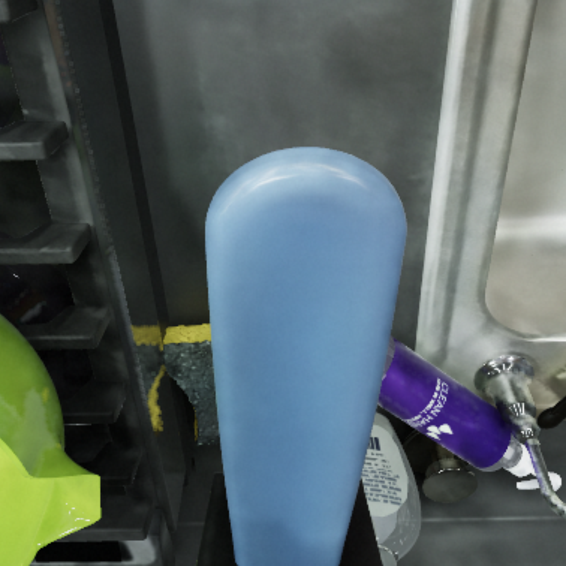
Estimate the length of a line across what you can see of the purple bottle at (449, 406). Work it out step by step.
Physical size ~ 4.5 cm
Endpoints: (429, 436), (463, 386)
Size in pixels = sqrt((463 - 429)**2 + (436 - 386)**2) = 60 px
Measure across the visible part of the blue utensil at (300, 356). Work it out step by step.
Physical size ~ 1.7 cm
Endpoints: (212, 356), (386, 356)
Size in pixels = 386 - 212 = 174 px
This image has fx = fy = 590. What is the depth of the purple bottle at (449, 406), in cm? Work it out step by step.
Depth = focal length * physical size / size in pixels = 590 * 4.5 / 60 = 44.2 cm
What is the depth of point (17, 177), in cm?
34.3
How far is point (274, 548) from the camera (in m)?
0.078
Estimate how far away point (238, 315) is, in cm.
5.3
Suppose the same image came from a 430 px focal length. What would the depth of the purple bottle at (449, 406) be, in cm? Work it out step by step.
Depth = focal length * physical size / size in pixels = 430 * 4.5 / 60 = 32.2 cm
